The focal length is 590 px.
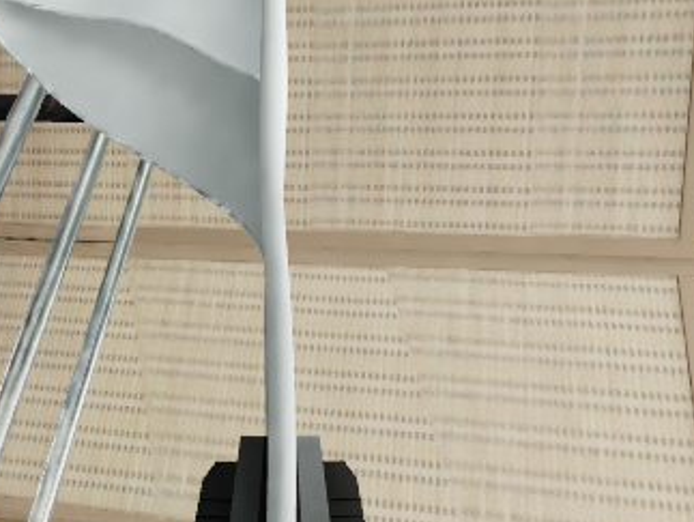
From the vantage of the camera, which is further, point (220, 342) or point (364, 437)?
point (220, 342)

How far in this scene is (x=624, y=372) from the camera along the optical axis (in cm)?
94.0

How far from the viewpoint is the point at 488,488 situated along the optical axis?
886 millimetres

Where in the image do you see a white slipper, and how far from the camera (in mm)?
(172, 87), 209 mm

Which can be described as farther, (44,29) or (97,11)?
(44,29)

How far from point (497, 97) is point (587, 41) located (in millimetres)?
157

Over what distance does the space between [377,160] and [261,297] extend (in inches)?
12.23

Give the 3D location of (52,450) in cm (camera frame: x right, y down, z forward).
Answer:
(-14.7, 9.4, 27.5)

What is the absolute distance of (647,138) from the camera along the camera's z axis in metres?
0.990

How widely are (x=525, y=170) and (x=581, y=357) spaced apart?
310 mm

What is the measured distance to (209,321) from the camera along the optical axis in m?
1.000

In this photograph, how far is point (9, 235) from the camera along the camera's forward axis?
3.522ft

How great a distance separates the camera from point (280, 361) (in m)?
0.100

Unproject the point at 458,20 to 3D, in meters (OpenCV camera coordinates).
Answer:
(0.180, -0.397, 1.001)

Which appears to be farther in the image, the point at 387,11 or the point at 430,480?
the point at 387,11

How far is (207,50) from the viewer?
13.9 cm

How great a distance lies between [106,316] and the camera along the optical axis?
1.032ft

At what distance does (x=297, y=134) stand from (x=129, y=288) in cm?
41.2
